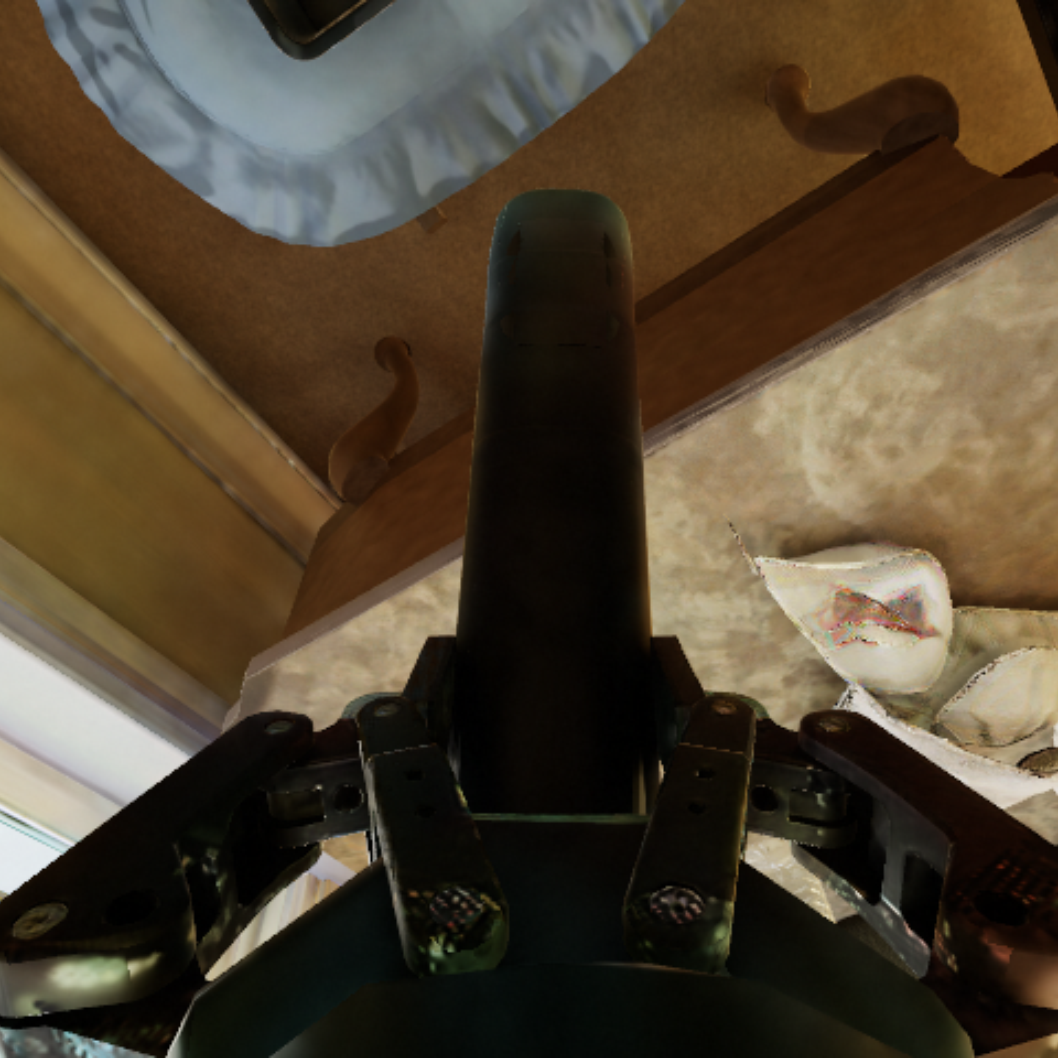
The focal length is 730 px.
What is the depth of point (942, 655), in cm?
43.4
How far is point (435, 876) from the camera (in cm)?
8.6
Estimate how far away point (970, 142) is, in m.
0.83
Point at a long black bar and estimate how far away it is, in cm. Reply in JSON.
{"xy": [523, 691], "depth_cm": 16.2}
